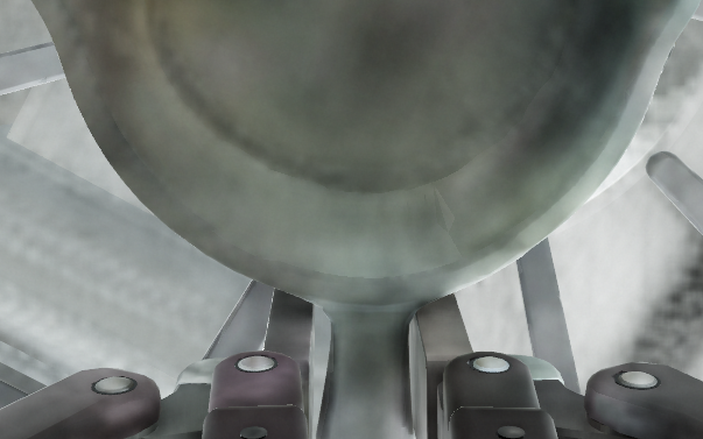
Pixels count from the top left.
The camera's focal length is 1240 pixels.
I want to know how far point 238,99 is from the camera. (in cm) Round it. Digits only.
Answer: 21
Is point 30,367 farther from the camera than point 430,122, or is it the other way around?
Answer: point 30,367
which one is more distant point 688,367 or point 654,54
Answer: point 688,367
What's the depth of point 9,240 in this frame, in cm? Round it. Digits only.
Answer: 34
Point 430,122 and point 688,367: distance, in cm? Round it. Digits only.
Answer: 18
